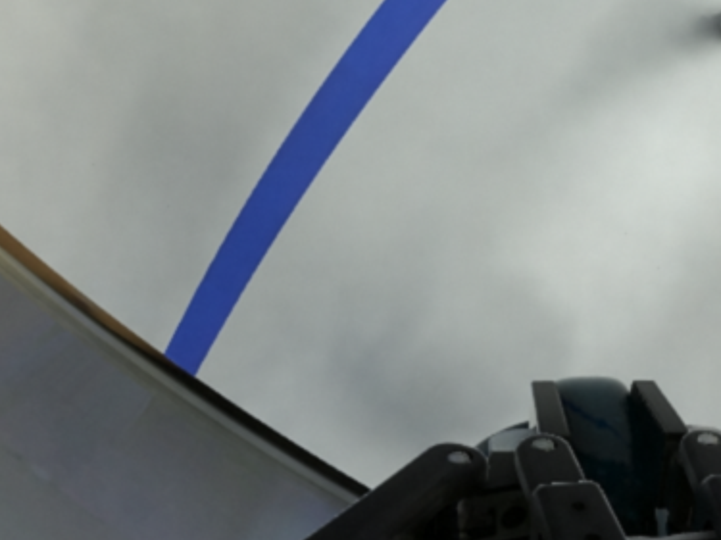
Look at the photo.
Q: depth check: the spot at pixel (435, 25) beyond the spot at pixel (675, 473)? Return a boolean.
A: true
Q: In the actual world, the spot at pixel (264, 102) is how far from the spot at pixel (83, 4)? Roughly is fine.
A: 13 cm
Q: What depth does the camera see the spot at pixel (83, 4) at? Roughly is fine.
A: 28 cm
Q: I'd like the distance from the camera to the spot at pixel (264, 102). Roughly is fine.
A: 28 cm
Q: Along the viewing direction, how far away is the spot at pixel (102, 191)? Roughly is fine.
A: 31 cm
